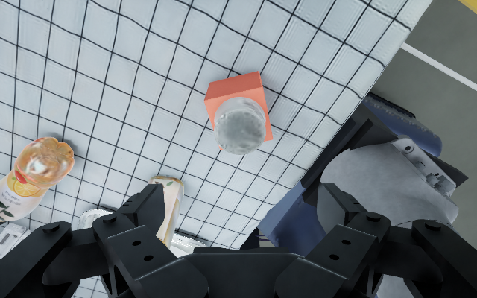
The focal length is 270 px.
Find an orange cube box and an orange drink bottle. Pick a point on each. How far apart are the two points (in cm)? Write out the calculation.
Orange cube box: pixel (241, 86), depth: about 31.7 cm
Orange drink bottle: pixel (19, 201), depth: about 40.4 cm
Gap in the image plane: about 37.1 cm
Depth gap = 40.4 - 31.7 = 8.7 cm
Distance = sqrt(gap in the image plane^2 + depth gap^2) = sqrt(37.1^2 + 8.7^2) = 38.1 cm
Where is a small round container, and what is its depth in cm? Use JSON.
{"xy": [232, 102], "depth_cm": 29.6}
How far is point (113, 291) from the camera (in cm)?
8.6
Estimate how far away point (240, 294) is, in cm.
6.7
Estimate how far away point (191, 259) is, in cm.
8.0
